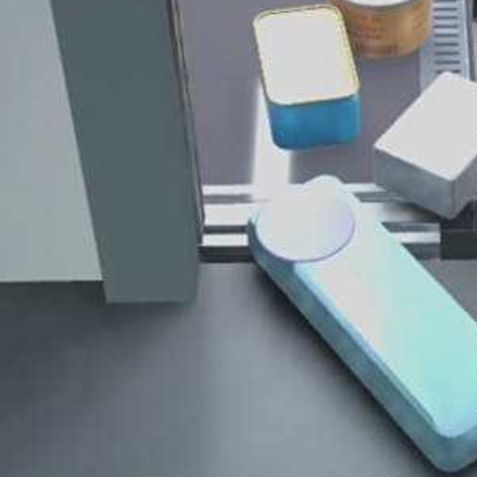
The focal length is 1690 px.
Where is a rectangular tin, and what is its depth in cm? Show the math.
Position in the image: (297, 48)
Edges: (261, 83), (356, 70)
Apparent span = sqrt((356 - 261)^2 + (83 - 70)^2) = 96 px
Physical span ≈ 6.9 cm
Distance from the camera = focal length * physical span / apparent span = 1690 * 6.9 / 96 = 121.5 cm
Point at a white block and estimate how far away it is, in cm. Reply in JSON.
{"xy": [435, 145], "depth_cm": 116.1}
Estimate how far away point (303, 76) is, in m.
1.21
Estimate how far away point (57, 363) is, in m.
1.09
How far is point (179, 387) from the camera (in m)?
1.07
